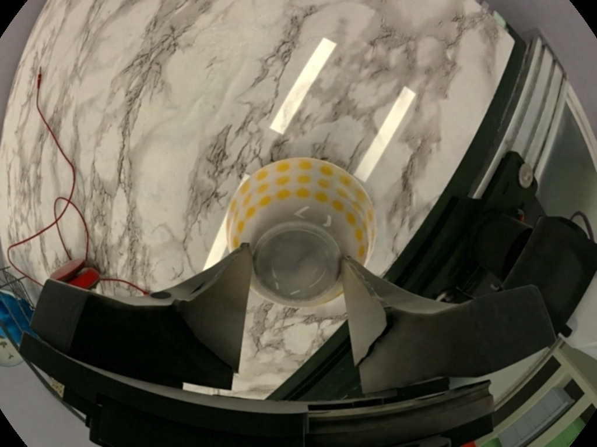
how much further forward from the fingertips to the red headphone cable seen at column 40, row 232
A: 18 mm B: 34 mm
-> A
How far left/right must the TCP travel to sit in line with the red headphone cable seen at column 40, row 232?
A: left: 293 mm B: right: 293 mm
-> A
